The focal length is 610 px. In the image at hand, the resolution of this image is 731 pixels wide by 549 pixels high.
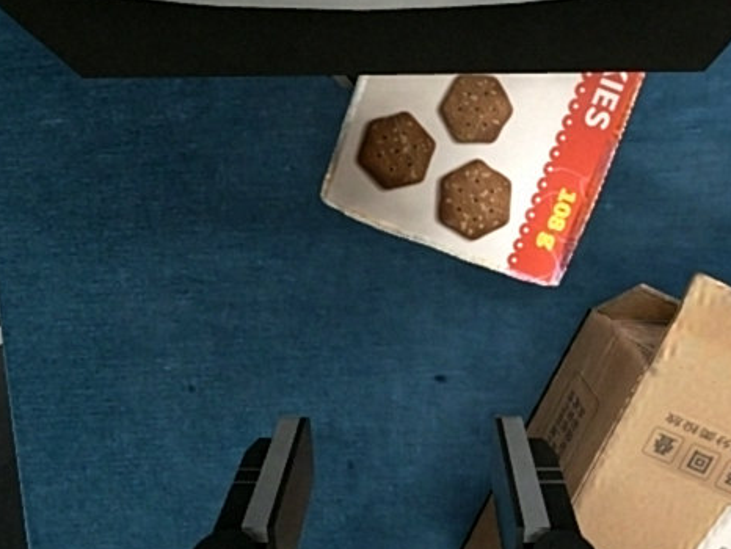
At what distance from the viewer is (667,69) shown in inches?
3.21

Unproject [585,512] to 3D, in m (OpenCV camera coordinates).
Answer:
(0.084, 0.089, 0.227)

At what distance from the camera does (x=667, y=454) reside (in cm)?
21.8

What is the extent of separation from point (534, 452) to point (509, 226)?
0.347 feet

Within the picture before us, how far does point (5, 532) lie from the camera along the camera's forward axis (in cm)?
36.6

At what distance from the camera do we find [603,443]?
0.725ft

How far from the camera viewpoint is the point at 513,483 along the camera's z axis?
131mm

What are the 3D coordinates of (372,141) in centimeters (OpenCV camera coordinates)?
(0.3, -5.0, 22.8)

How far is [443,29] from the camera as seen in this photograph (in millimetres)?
74

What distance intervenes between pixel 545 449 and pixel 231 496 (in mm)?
73

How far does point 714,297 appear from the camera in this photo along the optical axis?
0.663 ft

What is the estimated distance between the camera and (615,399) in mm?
224

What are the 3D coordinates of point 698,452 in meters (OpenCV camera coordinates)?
(0.123, 0.065, 0.216)

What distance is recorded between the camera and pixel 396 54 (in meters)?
0.08

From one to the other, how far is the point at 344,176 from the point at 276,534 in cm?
13.8
